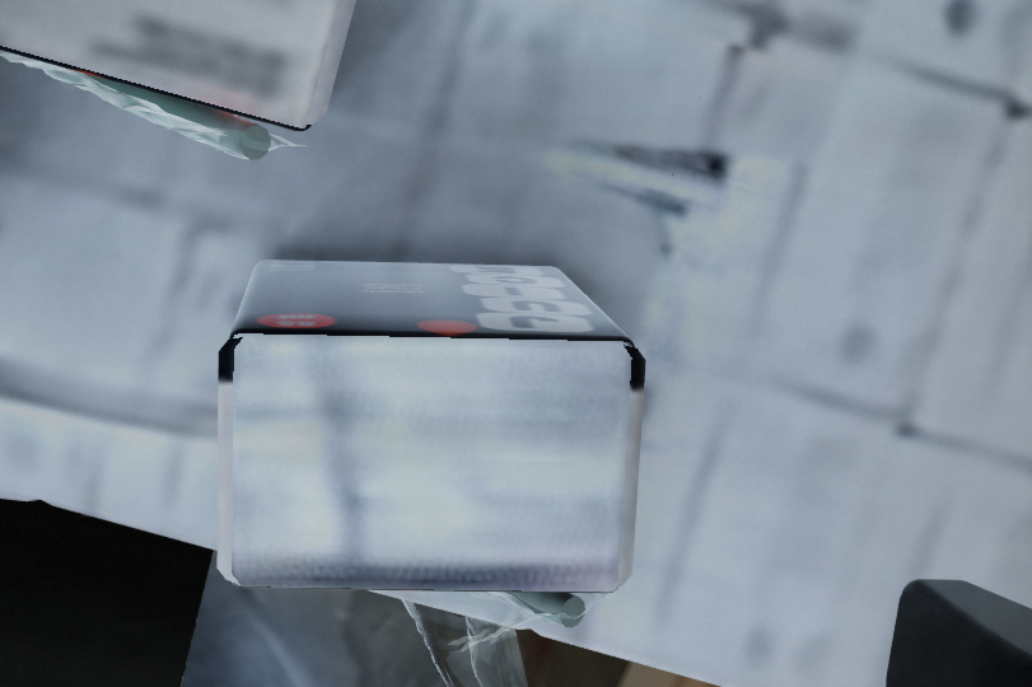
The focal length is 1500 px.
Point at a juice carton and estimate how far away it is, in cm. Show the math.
Pixel: (348, 373)
Edges: (217, 436), (639, 450)
Apparent size = sqrt((639 - 217)**2 + (450 - 436)**2) = 422 px
Real size ~ 4.9 cm
Depth = focal length * real size / apparent size = 1500 * 4.9 / 422 = 17.4 cm
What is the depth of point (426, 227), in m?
0.231
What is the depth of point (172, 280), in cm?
23.1
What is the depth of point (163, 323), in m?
0.233
